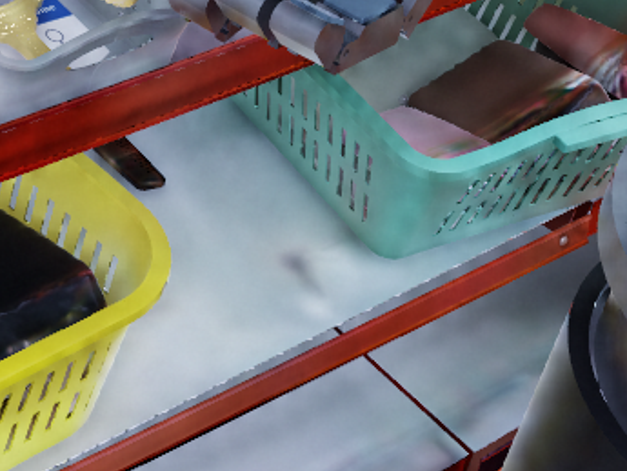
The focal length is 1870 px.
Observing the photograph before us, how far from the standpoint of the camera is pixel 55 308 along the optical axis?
3.646 ft

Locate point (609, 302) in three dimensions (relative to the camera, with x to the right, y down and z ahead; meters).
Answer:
(0.095, 0.022, 0.605)

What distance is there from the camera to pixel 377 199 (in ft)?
4.387

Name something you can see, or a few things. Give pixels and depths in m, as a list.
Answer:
- teal tray [397,197]: 1.313 m

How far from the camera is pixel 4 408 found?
112.0cm

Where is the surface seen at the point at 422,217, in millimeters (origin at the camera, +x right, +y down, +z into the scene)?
(77, -13, 1334)

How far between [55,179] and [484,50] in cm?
43.2

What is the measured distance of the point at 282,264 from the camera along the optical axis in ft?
4.433

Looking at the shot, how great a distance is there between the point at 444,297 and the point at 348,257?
0.079 meters

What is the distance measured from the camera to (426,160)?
49.42 inches

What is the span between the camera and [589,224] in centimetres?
150.1

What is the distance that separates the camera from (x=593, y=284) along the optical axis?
2.061 feet

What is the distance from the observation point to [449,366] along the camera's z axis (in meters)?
1.769
